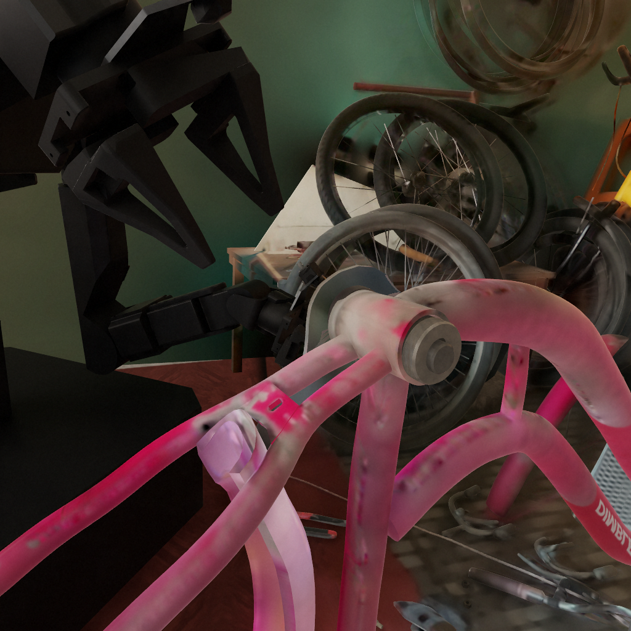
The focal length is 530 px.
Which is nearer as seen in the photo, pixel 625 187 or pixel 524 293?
pixel 524 293

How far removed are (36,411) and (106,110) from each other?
2.569 ft

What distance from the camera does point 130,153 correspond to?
244mm

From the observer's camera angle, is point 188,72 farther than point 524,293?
No

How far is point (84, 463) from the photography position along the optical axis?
2.531 feet

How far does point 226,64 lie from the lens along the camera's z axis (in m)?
0.282

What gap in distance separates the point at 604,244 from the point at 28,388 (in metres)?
1.533

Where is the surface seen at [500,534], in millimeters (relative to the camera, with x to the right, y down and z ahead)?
(347, 411, 1004)

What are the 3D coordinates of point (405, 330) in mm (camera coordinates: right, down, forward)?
(45, 7, 264)

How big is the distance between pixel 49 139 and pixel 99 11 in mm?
65

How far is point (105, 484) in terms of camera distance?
0.894 feet

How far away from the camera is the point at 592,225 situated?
62.37 inches

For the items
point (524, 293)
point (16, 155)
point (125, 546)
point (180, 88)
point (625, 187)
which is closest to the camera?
point (180, 88)

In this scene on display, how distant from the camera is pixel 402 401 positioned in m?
0.301

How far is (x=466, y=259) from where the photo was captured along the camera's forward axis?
1333mm

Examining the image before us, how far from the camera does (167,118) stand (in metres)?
0.309

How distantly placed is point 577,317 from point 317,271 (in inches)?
18.44
